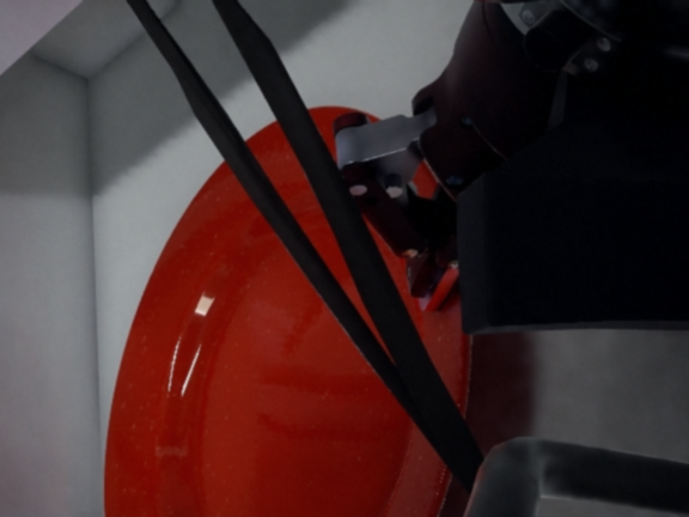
Query: Now find how far the spot at pixel 309,145 is from the spot at pixel 224,227.
(A) 8.1 inches (B) 12.5 inches
Result: (B)
Query: Depth estimate for the spot at pixel 224,227, please.
(A) 50.8 inches (B) 25.6 inches
Result: (B)
Query: The spot at pixel 565,2 — depth?
(A) 12.8 inches (B) 3.3 inches (C) 6.5 inches (D) 24.9 inches
Result: (A)
Query: Estimate depth: the spot at pixel 40,227.
(A) 29.3 inches (B) 45.4 inches
Result: (A)
